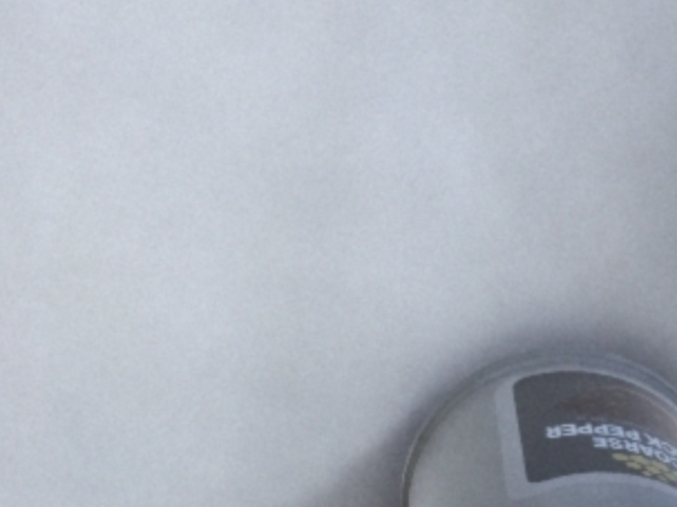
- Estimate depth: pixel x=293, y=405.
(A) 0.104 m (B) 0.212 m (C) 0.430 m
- B
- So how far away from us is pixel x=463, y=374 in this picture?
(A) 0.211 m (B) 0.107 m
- A
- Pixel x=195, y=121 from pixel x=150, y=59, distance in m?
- 0.010 m.
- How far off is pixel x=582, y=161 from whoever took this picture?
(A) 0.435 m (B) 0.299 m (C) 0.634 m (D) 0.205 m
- D
